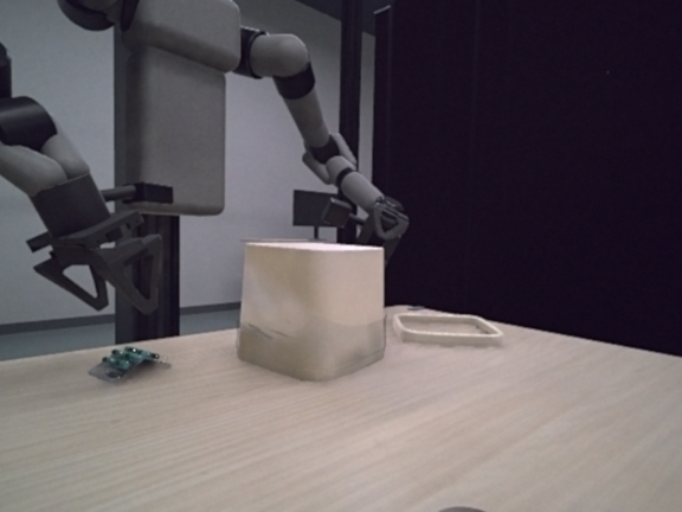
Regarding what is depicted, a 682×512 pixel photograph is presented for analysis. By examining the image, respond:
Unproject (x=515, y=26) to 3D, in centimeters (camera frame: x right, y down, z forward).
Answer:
(71.6, -94.5, 170.9)

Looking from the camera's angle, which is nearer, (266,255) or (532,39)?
(266,255)

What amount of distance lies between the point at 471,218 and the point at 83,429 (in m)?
1.772

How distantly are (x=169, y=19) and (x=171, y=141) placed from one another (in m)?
0.196

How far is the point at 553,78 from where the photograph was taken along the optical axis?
5.365ft

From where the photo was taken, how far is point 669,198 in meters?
1.352

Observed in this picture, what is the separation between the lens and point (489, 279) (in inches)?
72.64

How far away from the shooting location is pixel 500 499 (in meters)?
0.258

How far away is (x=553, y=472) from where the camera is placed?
291 mm

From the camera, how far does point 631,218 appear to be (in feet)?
4.744

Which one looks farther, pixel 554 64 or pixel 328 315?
pixel 554 64

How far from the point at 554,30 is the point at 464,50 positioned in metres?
0.395

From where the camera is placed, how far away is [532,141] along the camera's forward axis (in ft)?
5.526

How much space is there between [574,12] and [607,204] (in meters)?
0.741

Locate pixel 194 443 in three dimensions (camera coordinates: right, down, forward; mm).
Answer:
(-113, 144, 309)

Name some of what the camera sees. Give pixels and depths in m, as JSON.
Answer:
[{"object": "green capsule blister pack", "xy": [107, 372], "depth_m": 0.432}]

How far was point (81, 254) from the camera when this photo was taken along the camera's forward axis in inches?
14.39

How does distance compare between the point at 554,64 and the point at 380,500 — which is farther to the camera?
the point at 554,64
